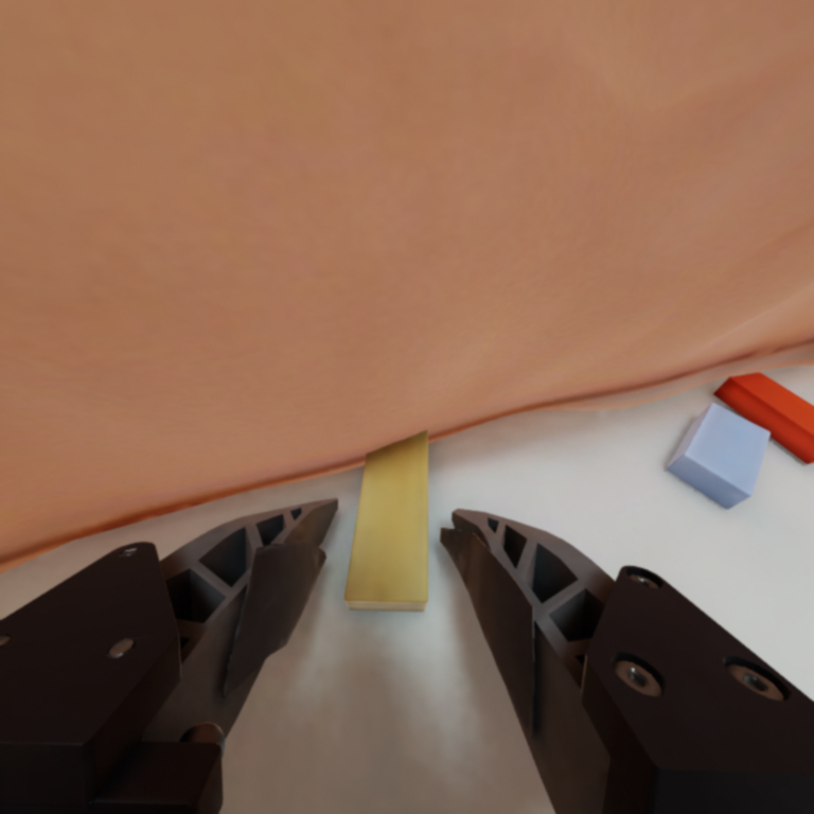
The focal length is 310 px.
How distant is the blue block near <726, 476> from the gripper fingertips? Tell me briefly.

Close to 6.1 inches.

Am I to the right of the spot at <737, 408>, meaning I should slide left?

No.

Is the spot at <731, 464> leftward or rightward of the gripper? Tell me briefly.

My answer: right.

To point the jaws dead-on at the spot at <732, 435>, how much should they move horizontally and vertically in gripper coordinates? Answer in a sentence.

Go 7.0 inches to the right and 1.0 inches up.

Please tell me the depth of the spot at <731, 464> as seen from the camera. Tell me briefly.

5.8 inches or so.

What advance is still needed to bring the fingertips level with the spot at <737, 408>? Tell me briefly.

Estimated 3.0 inches.

